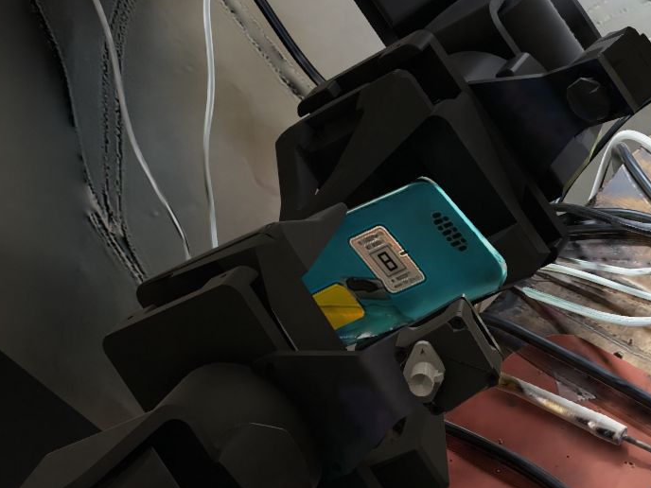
| nearest pick (the white screwdriver located at 590,424, the spot at 255,467) | the spot at 255,467 |
| farther item, the spot at 50,170 vs the spot at 385,128 | the spot at 50,170 |
| sensor-to-spot at 650,480 distance | 4 ft |
| farther object (the spot at 247,462 | the spot at 93,359) | the spot at 93,359 |
| spatial distance the white screwdriver located at 590,424 to the spot at 247,462 | 1 ft |
| straight-line distance the spot at 50,170 to the spot at 418,479 | 4 ft |
